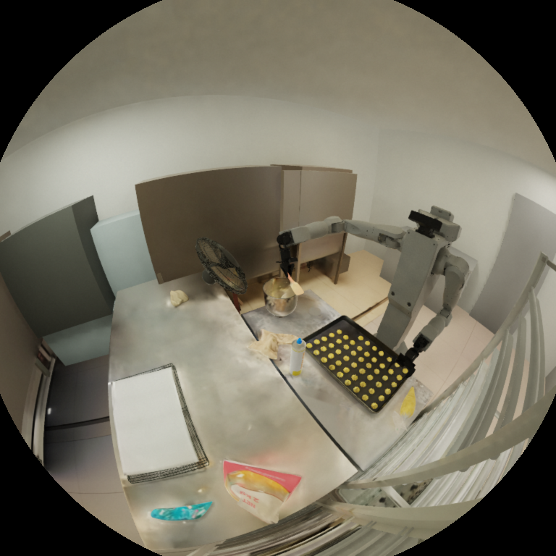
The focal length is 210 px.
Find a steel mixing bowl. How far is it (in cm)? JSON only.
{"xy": [274, 295], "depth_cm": 144.0}
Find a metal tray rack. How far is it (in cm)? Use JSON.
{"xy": [426, 449], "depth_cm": 32.8}
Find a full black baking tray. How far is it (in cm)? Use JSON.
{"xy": [345, 329], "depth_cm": 125.8}
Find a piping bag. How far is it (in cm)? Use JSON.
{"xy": [410, 405], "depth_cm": 71.0}
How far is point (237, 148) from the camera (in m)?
2.06
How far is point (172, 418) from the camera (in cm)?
71.9
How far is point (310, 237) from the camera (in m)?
1.20
